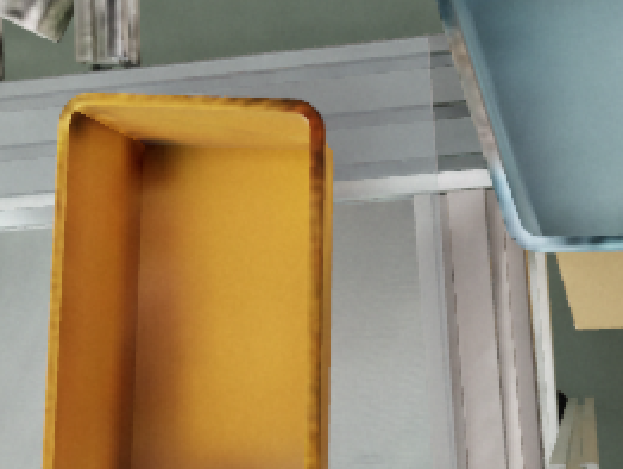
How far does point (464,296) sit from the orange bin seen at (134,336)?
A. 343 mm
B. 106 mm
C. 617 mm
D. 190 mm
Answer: D. 190 mm
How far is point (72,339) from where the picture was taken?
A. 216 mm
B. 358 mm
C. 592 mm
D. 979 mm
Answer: C. 592 mm
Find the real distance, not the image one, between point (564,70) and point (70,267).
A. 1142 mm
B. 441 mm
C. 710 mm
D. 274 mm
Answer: D. 274 mm
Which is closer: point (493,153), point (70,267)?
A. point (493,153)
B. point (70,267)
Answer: A. point (493,153)
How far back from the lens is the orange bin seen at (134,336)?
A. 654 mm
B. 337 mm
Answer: A. 654 mm
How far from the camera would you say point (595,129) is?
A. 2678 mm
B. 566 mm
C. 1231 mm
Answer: B. 566 mm
